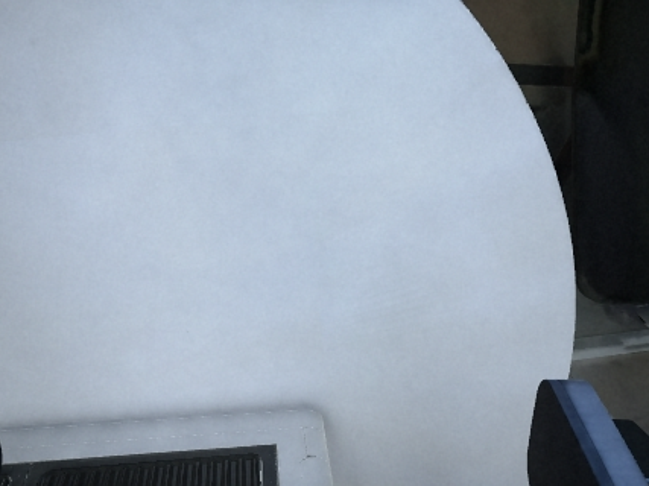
pixel (406, 104) z distance from camera: 495 mm
pixel (474, 105) depth: 501 mm
farther from lens, pixel (295, 450) or pixel (6, 35): pixel (295, 450)
camera proximity pixel (613, 12) vs pixel (400, 145): pixel (400, 145)
range to pixel (446, 35): 478 mm
